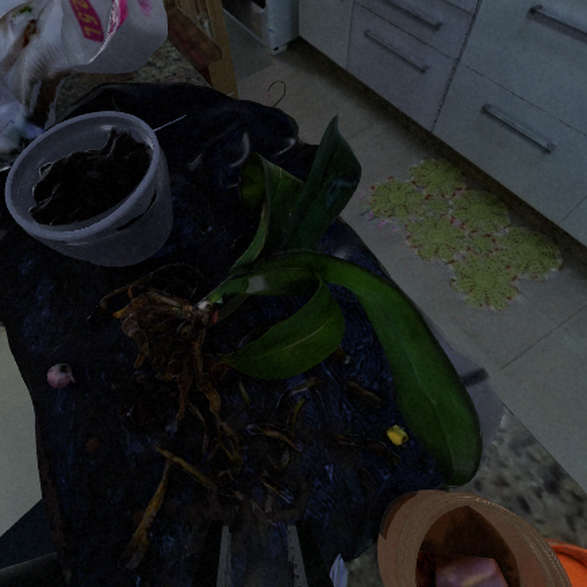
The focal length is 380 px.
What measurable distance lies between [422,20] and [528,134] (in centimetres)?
58.1

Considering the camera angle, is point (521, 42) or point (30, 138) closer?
point (30, 138)

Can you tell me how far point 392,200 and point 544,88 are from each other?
0.652m

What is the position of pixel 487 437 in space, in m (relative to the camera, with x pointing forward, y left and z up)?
(0.325, -0.146, -0.108)

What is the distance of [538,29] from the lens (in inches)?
44.56

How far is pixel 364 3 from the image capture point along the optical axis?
5.114 ft

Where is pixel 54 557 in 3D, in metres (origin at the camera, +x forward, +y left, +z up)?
(0.754, 0.482, -0.524)

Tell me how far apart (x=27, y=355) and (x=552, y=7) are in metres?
1.500

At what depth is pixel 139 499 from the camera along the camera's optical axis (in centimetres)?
30.6

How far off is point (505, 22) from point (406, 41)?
420 mm

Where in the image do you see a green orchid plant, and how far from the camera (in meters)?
[277, 199], 0.375 meters

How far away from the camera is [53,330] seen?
365 millimetres

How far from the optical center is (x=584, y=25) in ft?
3.430

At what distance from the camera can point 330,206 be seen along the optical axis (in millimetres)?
362

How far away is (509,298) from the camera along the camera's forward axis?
153.7 centimetres

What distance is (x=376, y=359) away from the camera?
1.154 ft

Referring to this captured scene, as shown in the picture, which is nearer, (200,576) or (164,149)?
(200,576)

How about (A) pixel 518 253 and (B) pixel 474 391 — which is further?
(A) pixel 518 253
